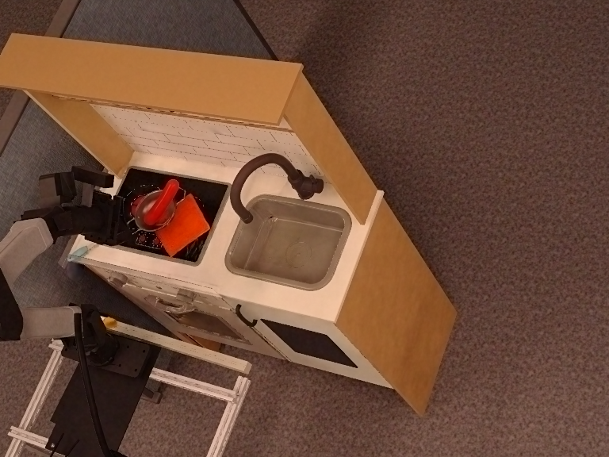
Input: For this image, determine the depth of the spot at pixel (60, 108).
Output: 207 centimeters
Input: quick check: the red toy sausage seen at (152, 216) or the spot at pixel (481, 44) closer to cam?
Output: the red toy sausage seen at (152, 216)
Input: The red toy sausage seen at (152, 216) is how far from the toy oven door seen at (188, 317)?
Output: 34 centimeters
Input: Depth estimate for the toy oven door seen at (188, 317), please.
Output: 238 centimeters
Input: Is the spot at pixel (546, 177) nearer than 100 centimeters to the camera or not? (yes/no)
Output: no
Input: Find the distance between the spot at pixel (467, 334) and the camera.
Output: 250 centimeters
